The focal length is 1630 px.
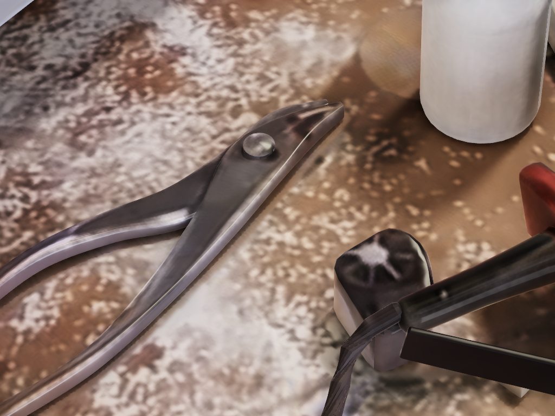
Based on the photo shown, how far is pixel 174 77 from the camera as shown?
692 mm

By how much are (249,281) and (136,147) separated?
85 mm

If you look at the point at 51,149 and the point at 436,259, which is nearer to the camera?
the point at 436,259

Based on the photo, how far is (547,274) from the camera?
1.874 feet

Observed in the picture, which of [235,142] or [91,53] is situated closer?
[235,142]

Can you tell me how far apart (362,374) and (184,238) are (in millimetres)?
89

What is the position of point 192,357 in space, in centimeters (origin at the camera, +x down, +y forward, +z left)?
(5.5, 59.8, 3.1)

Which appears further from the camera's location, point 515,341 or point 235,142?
point 235,142

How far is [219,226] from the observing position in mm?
627

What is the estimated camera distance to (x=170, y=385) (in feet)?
1.938

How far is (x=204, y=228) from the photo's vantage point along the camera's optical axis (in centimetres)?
62.8

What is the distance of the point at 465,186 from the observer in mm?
648

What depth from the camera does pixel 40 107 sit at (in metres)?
0.683

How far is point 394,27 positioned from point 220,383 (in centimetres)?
19.8

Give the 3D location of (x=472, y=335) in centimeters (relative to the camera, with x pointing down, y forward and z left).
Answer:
(4.7, 60.1, -7.2)

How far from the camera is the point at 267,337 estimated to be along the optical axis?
0.603m

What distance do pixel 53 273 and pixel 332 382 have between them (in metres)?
0.126

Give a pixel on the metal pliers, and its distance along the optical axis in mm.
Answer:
(204, 195), 641 mm
